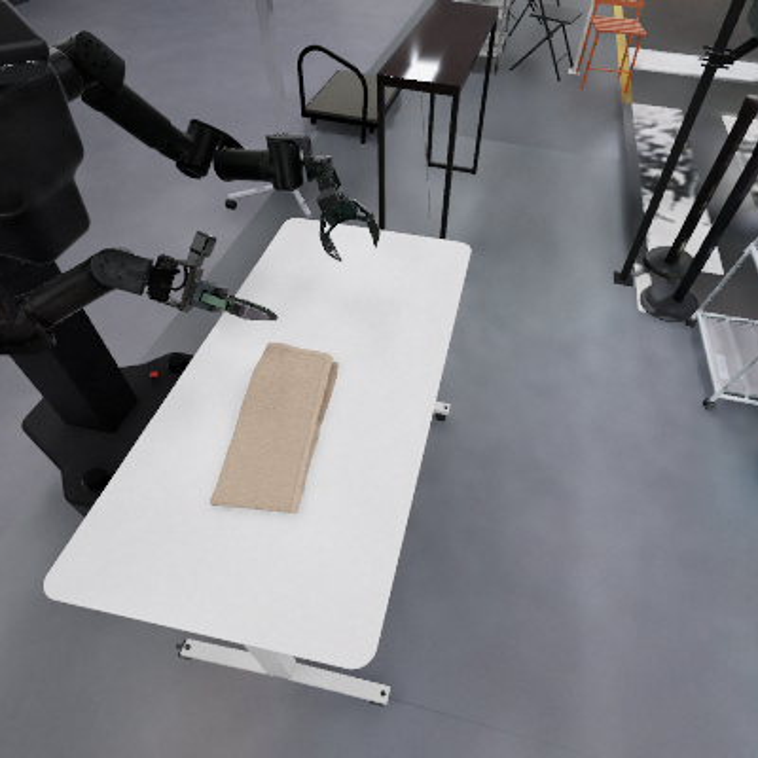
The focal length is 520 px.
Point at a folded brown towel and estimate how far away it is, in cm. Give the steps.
Pixel: (288, 379)
Endpoints: (236, 419), (316, 442)
Size in pixels = sqrt((316 - 236)^2 + (442 - 419)^2) = 83 px
Actual size ≈ 17.5 cm
Depth = focal length * actual size / size in pixels = 520 * 17.5 / 83 = 109.6 cm
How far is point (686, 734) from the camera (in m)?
1.469
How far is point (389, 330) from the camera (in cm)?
133.5
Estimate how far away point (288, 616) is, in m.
0.878
